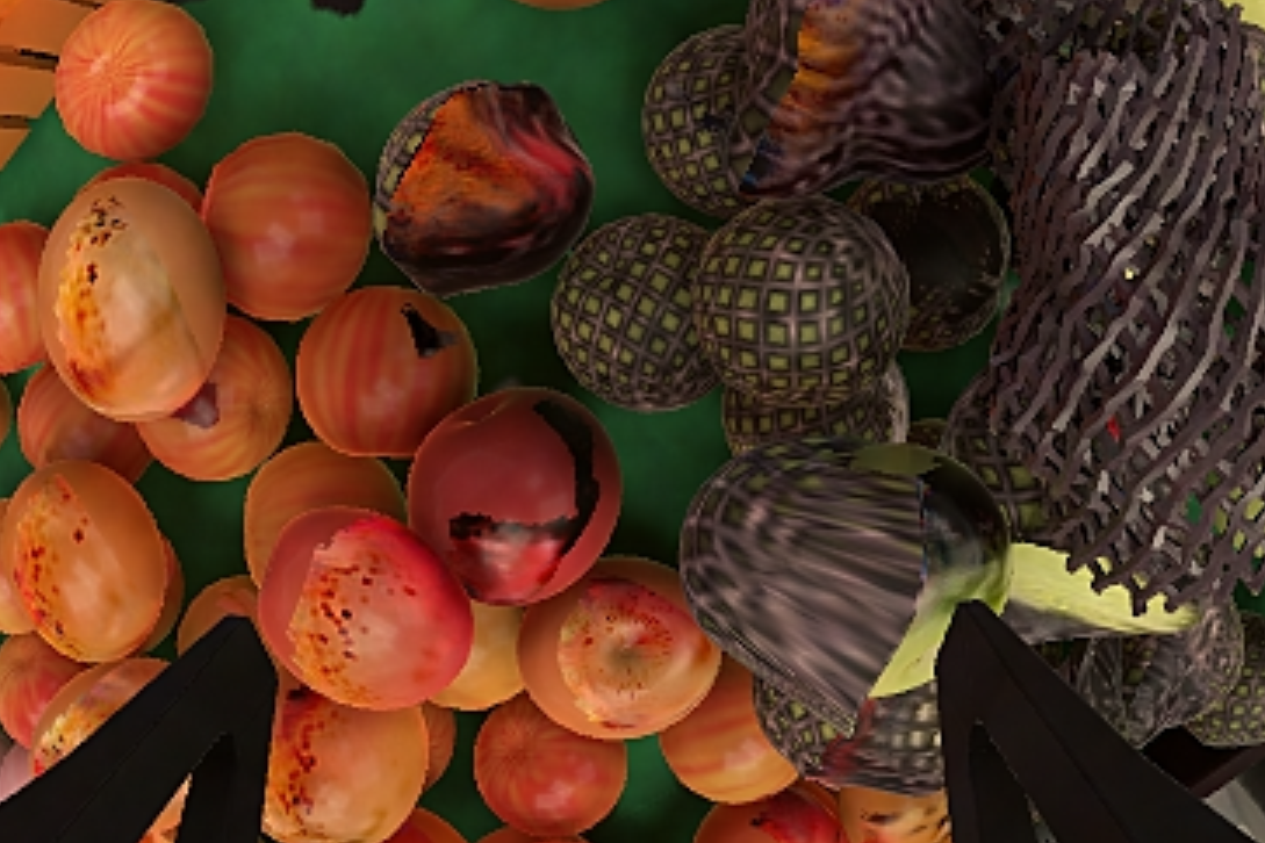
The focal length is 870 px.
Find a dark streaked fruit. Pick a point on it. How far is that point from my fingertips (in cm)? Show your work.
Where the fingertips would meet: at (595, 647), depth ≈ 10.5 cm
Dark streaked fruit: at (841, 590), depth ≈ 17.8 cm
Forward = object depth − fingertip depth = 17.8 − 10.5 = 7.3 cm
Right of the fingertips ≈ 4.7 cm
Down from the fingertips ≈ 0.5 cm
Straight-line distance = √(forward² + right² + down²) = √(7.3² + 4.7² + 0.5²) = 8.7 cm
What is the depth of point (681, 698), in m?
0.32
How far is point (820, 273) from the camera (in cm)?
24.0
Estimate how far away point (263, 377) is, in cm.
33.6
